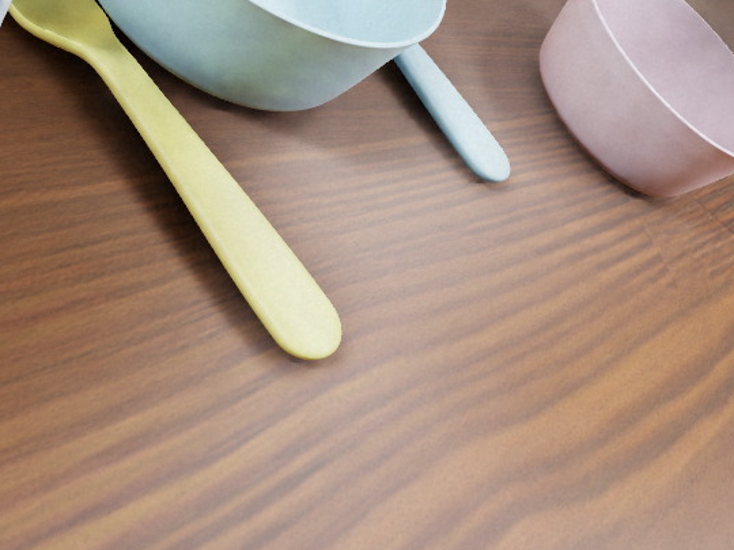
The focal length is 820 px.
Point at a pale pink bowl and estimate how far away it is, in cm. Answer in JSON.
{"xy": [688, 99], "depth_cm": 42.0}
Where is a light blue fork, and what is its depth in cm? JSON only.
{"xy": [494, 166], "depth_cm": 30.5}
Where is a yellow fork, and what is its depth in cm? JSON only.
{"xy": [268, 294], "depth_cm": 20.9}
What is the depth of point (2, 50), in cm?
21.3
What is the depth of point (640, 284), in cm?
33.6
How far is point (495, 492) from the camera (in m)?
0.230
